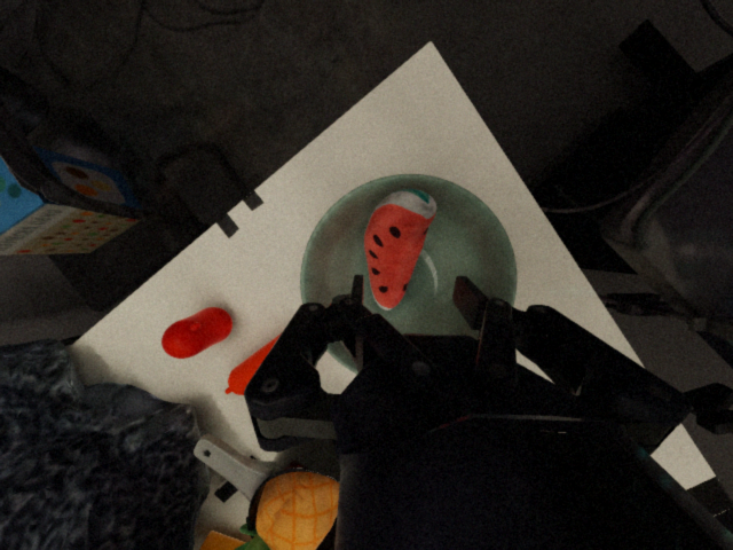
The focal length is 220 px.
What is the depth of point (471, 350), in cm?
9.1
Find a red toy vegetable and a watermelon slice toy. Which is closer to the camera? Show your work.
Red toy vegetable: pixel (192, 342), depth ≈ 22.4 cm
Watermelon slice toy: pixel (401, 237), depth ≈ 16.6 cm
Compare the depths: 16.6 < 22.4
Closer: watermelon slice toy
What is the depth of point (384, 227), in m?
0.164
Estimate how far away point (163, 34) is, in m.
0.953
